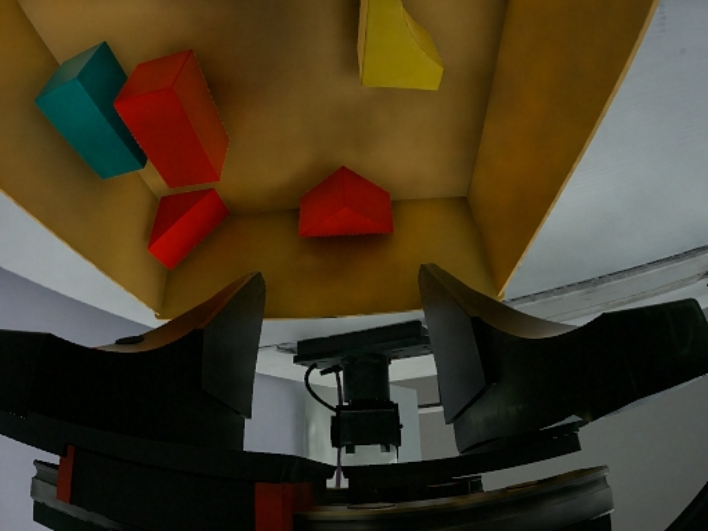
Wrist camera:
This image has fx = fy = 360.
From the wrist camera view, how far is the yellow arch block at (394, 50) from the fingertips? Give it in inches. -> Around 3.3 in to the yellow arch block at (394, 50).
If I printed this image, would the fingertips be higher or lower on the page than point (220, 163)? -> The fingertips are lower in the image.
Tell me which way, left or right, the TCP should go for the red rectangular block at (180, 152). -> Left, as far as I can tell.
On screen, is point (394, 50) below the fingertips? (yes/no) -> No.
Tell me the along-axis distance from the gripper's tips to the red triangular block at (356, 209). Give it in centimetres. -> About 3.1 cm, forward only.
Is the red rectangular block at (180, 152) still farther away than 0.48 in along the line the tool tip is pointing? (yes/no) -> yes
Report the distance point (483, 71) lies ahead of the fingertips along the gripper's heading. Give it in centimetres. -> About 4.8 cm along the axis.
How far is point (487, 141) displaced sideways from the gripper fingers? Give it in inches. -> Estimate: 2.6 in to the right.
